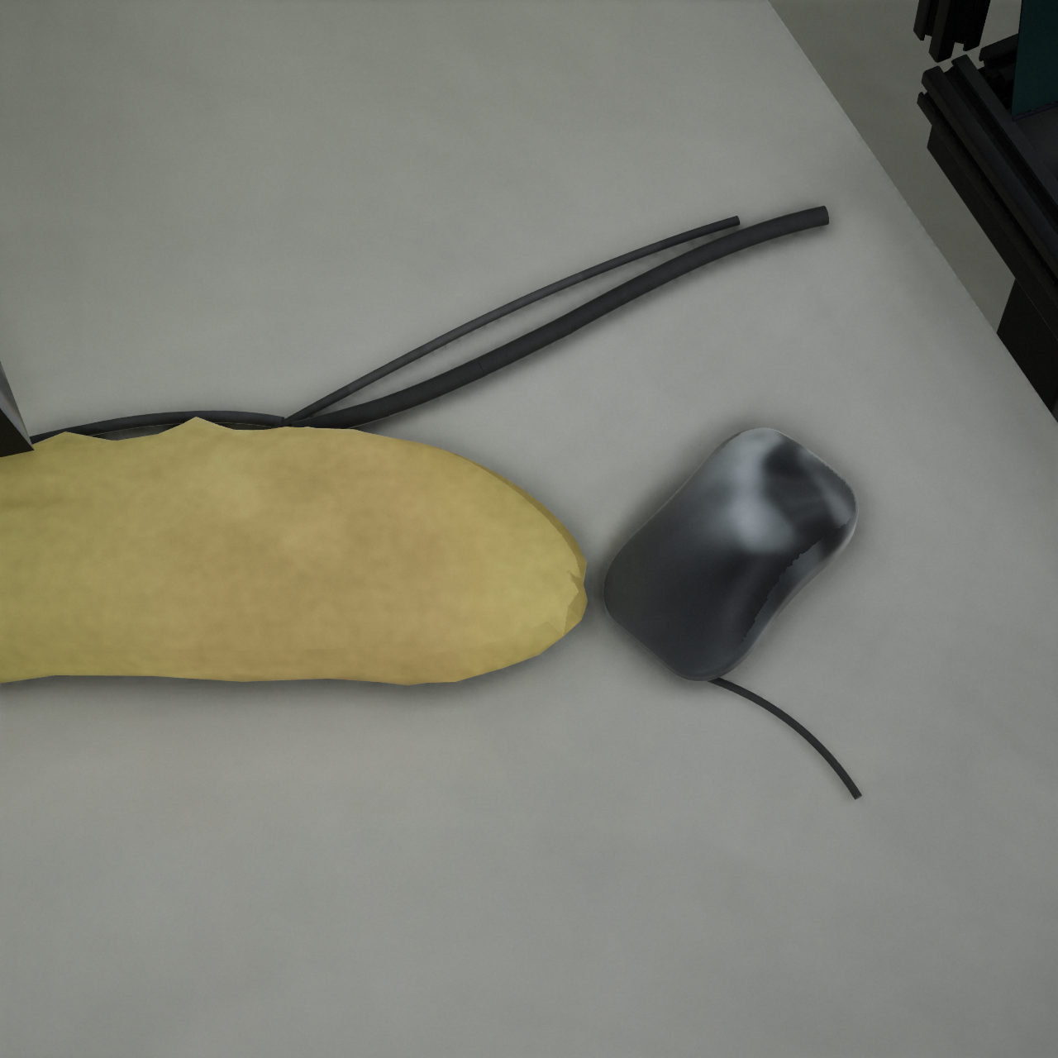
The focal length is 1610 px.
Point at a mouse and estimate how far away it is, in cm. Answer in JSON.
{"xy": [766, 483], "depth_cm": 57.1}
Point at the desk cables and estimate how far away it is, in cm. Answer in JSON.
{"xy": [382, 406], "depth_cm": 62.9}
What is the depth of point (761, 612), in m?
0.56
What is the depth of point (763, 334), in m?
0.64
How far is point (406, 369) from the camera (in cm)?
64.4
